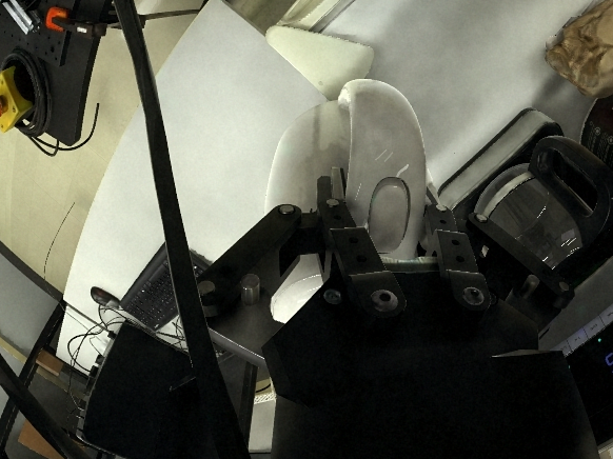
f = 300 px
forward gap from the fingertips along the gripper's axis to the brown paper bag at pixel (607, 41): 121 mm
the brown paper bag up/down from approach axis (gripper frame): up: 140 mm
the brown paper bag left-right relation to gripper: right
